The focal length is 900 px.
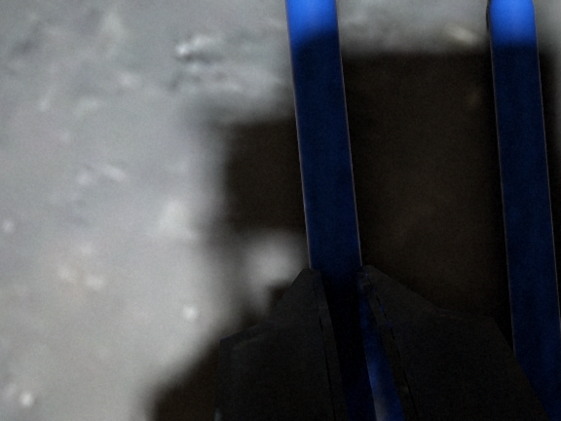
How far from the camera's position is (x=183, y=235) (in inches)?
6.28

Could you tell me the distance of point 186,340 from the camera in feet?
0.516

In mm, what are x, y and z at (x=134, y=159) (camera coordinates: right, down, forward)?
(-26, -9, 163)

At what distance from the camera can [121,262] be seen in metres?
0.161

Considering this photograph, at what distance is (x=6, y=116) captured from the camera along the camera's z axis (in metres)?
0.168

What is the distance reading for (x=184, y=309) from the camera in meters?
0.158

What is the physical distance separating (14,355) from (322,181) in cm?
7.1

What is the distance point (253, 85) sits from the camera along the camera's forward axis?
160 mm

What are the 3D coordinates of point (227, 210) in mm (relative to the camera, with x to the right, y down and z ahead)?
(-9, 0, 159)

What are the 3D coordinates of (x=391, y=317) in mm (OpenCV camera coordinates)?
(12, 12, 102)

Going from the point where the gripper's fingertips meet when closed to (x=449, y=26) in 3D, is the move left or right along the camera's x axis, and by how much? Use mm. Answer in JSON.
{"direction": "right", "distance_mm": 21}

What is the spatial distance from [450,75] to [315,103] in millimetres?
36

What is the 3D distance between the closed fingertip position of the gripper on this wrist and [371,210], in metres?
0.023

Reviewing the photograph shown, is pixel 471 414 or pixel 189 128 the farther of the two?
pixel 189 128

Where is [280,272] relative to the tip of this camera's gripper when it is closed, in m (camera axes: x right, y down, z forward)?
(-0.008, 0.000, 0.021)

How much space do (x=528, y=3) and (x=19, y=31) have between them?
0.303 ft

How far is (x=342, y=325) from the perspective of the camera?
12.6cm

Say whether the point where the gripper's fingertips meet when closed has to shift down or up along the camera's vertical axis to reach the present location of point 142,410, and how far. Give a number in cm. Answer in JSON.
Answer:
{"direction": "down", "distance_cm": 2.5}

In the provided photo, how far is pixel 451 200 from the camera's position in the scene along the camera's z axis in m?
0.152

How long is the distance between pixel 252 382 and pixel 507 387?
0.024m

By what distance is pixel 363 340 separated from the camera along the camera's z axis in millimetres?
124

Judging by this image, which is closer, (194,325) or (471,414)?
(471,414)

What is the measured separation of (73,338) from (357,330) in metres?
0.060

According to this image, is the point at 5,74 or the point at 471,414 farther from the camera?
the point at 5,74
